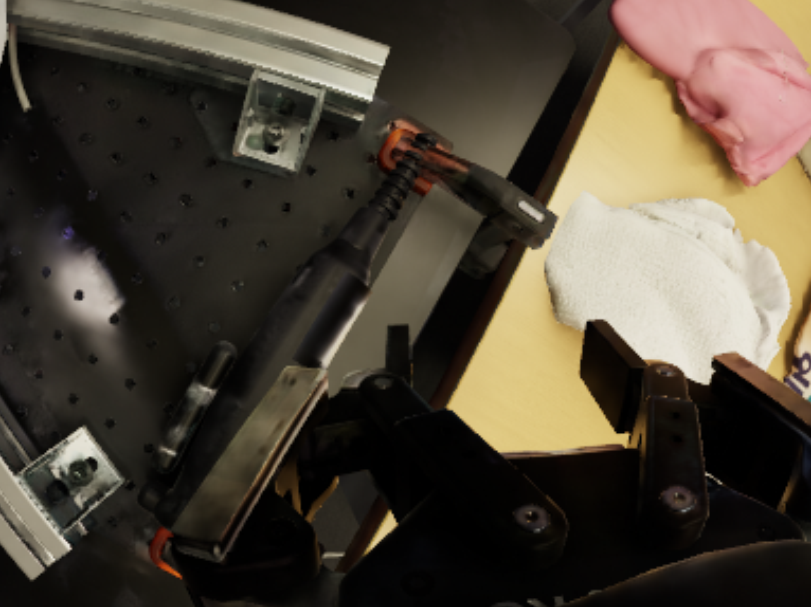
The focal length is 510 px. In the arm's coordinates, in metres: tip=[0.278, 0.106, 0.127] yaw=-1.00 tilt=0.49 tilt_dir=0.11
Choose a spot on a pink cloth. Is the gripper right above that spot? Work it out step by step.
Pink cloth: at (712, 51)
Where the gripper would land: (406, 344)
Error right in the image ≈ 0.258 m
Error up in the image ≈ 0.233 m
Image right, in the arm's axes = (cos(yaw), sin(yaw)) = (cos(-1.00), sin(-1.00)) = (0.540, -0.841)
Image up, in the arm's axes = (-sin(yaw), cos(yaw)) = (0.841, 0.540)
Move = error right × image right + error up × image up = 0.258 × (0.540, -0.841) + 0.233 × (0.841, 0.540) = (0.335, -0.091) m
Goal = tip + move = (0.278, 0.106) + (0.335, -0.091) = (0.613, 0.015) m
Length of the move = √(0.335² + (-0.091)²) = 0.347 m
Lined up (within 0.02 m)? 0.347 ≥ 0.02, so no
